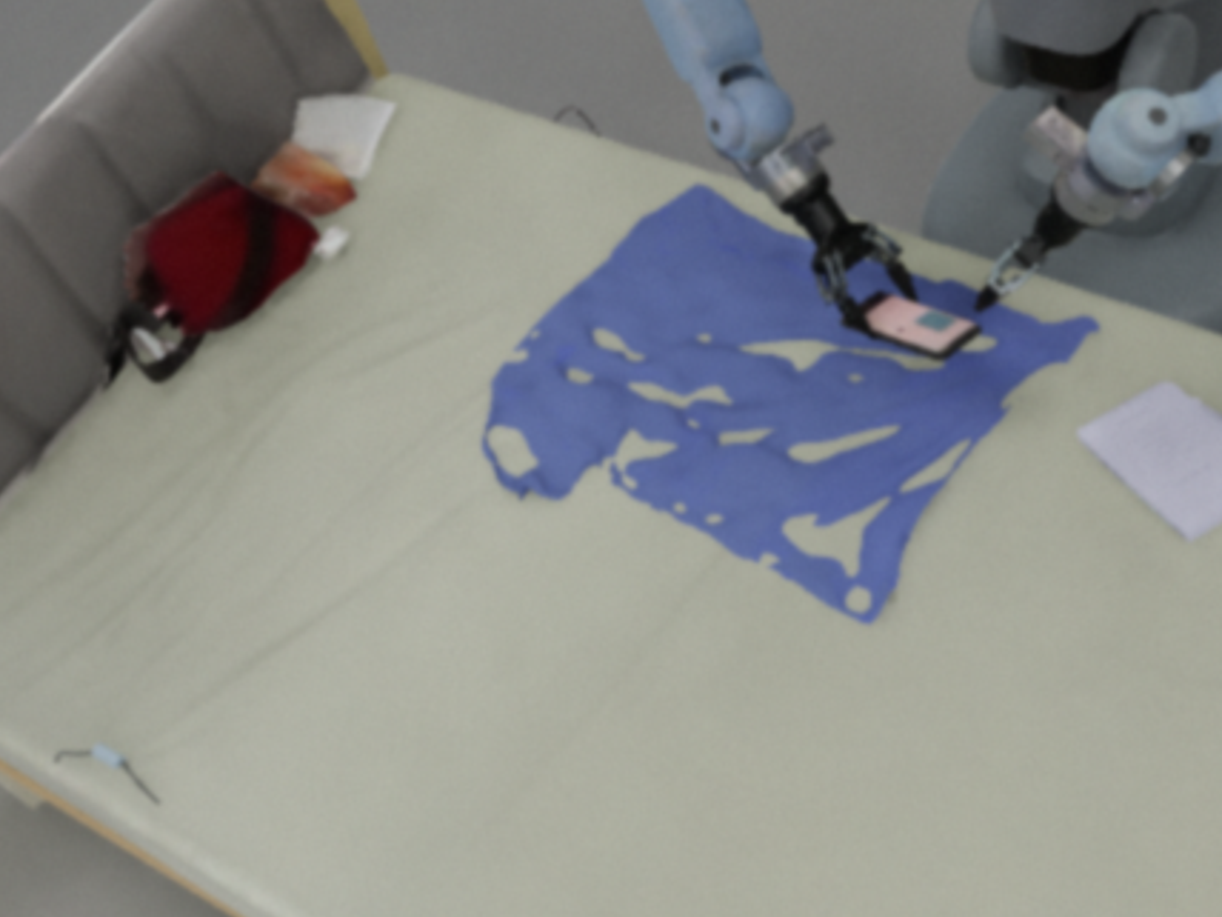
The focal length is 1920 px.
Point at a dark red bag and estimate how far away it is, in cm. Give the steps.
Pixel: (198, 272)
Edge pixels: (160, 212), (243, 319)
Apparent size = √((243 − 160)² + (319 − 212)²) = 135 px
Physical size ≈ 18.5 cm
Distance from the camera = focal length × physical size / apparent size = 1920 × 18.5 / 135 = 263.1 cm
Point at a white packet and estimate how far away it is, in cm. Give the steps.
Pixel: (338, 132)
Edge pixels: (294, 120), (376, 141)
Apparent size = √((376 − 294)² + (141 − 120)²) = 85 px
Physical size ≈ 12.3 cm
Distance from the camera = focal length × physical size / apparent size = 1920 × 12.3 / 85 = 277.8 cm
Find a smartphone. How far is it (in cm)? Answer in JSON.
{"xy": [889, 327], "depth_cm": 228.0}
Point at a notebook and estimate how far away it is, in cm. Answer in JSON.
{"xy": [1192, 487], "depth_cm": 220.3}
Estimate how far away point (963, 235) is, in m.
2.803
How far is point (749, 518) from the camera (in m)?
2.320
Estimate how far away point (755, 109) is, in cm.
224.1
